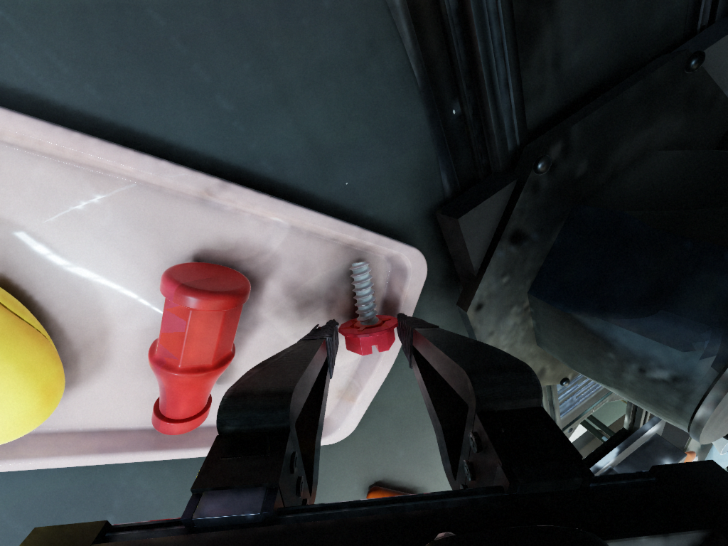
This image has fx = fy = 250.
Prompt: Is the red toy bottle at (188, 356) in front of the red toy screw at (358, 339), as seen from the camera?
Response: yes

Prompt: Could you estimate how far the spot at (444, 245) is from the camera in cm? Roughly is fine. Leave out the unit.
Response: 16

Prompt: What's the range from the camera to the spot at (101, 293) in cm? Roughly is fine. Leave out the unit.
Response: 11

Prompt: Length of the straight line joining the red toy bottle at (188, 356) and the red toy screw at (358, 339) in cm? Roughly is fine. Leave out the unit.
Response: 7

